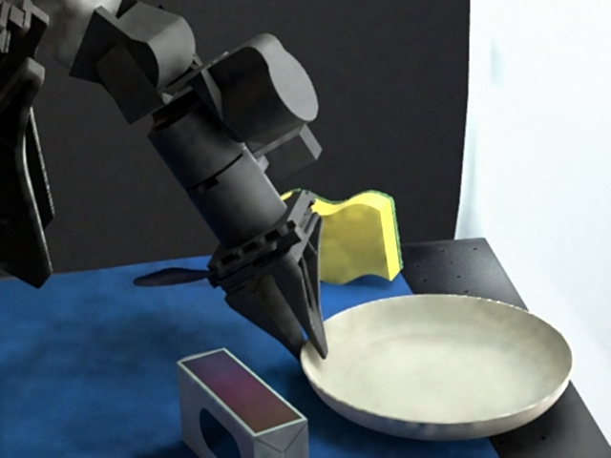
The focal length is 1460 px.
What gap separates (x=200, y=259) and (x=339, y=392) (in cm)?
28.2

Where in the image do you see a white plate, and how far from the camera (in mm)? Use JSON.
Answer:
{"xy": [512, 382], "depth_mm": 1068}

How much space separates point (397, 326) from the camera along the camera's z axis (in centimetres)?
114.4

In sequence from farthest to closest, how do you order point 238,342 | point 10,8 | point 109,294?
1. point 109,294
2. point 238,342
3. point 10,8

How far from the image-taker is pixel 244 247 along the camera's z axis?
1.068 m

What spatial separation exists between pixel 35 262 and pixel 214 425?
24.4cm

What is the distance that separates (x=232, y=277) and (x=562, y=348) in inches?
9.80

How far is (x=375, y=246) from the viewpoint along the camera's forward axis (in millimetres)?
1212

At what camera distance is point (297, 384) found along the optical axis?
42.57 inches

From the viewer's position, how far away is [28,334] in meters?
1.174

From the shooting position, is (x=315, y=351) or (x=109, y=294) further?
(x=109, y=294)

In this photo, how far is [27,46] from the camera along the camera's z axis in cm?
79.2

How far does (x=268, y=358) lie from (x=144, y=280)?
194mm

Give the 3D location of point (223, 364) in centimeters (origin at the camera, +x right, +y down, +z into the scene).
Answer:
(-5.5, 9.2, 98.3)

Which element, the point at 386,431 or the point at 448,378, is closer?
the point at 386,431

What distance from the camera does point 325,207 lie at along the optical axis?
4.045ft

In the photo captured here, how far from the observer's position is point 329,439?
100.8 cm

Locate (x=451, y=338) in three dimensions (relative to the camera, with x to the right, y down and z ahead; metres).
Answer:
(0.113, 0.085, 1.134)
